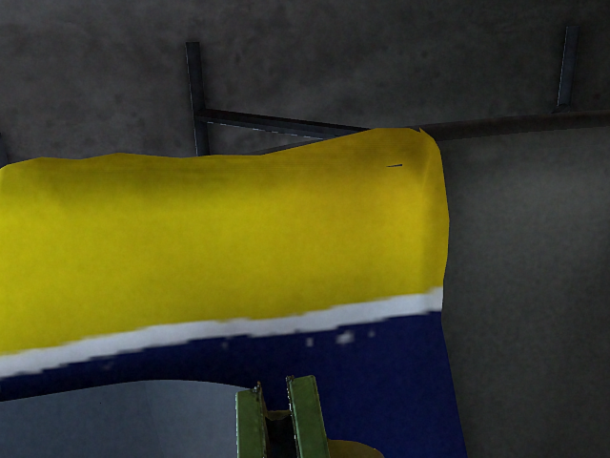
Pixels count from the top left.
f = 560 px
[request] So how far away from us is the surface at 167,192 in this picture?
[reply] 0.162 meters.
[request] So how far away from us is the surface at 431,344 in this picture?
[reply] 0.190 meters.
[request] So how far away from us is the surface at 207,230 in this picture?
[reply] 0.167 meters.
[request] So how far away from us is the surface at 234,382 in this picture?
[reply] 0.187 meters.
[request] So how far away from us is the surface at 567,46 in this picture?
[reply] 0.921 meters.
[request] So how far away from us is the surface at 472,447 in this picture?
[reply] 0.210 meters.
